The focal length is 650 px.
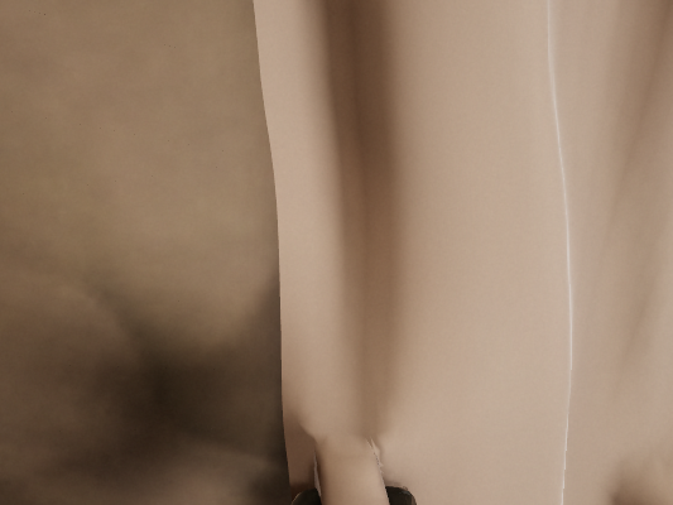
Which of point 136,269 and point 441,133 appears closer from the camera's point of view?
point 441,133

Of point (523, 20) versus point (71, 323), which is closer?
point (523, 20)

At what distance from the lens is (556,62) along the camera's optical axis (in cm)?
8.3

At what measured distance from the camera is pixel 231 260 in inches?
3.93

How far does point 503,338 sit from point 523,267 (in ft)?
0.034

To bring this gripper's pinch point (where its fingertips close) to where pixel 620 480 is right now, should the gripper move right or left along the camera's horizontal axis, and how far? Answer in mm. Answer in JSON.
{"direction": "right", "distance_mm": 54}

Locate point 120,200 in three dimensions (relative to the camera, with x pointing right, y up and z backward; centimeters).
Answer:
(-3.1, 0.7, -9.3)

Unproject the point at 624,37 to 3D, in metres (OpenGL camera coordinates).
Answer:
(0.038, 0.029, -0.086)

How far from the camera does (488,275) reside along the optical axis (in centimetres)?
8.2

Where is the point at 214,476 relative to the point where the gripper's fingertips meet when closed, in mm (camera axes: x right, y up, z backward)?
(-25, -1, -21)

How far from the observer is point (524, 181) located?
0.253 ft

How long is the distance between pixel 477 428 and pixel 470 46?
0.167ft

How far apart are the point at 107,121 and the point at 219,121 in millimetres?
15

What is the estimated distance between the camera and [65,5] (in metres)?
0.080

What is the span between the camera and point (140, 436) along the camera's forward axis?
0.370 ft

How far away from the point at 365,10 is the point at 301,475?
0.223ft

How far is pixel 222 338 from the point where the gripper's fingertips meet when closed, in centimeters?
3.4

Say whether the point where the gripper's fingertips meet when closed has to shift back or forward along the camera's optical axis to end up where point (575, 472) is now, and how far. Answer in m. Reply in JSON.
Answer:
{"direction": "forward", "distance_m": 0.028}

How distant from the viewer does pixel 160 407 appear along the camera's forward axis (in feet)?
0.363

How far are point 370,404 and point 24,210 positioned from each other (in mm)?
56

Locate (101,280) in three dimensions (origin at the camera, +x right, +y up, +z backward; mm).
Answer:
(-35, -4, -98)

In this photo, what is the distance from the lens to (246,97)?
89 mm

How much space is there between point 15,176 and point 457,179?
0.059 metres

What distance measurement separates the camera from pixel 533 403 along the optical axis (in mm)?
90
